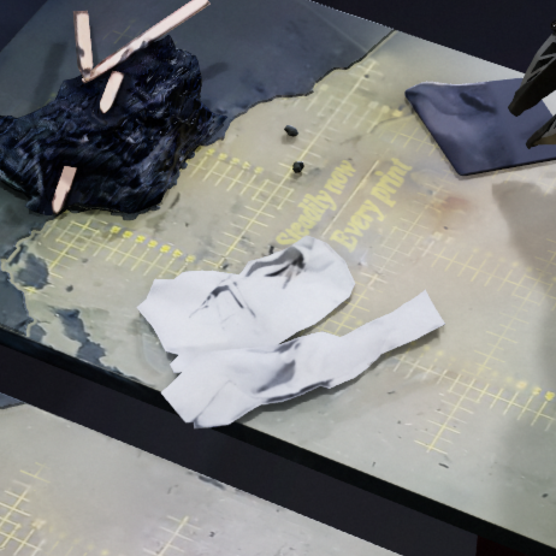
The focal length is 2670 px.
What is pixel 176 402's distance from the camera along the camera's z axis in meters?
1.738

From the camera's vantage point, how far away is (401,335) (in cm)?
177.9

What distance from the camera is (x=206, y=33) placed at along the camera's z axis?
2.005 metres

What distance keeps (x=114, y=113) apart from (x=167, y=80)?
0.150 ft

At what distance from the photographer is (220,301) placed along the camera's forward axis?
1782mm

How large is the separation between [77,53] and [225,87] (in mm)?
115

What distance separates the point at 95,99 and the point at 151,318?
0.615 feet

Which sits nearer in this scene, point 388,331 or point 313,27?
point 388,331

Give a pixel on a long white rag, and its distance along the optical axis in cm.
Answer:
(253, 371), 174.7 cm

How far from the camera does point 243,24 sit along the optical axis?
6.602 ft

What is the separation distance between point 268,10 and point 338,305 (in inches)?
12.46

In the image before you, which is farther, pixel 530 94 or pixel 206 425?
pixel 530 94

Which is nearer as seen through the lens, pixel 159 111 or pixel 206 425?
pixel 206 425

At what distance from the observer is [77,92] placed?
1.892 m

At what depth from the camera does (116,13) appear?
2.021m

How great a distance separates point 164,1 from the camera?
2031 mm

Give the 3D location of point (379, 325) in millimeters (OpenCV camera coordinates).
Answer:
(68, 32, 1789)

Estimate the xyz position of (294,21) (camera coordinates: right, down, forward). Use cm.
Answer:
(1.2, -19.4, 201.5)
